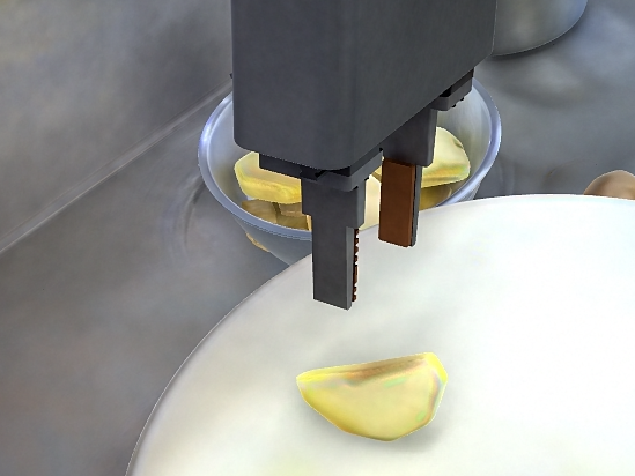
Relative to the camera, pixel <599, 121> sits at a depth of 80.1 centimeters.
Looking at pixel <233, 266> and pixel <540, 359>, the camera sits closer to pixel <540, 359>.
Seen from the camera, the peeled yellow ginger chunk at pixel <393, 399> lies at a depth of 52.1 centimeters.
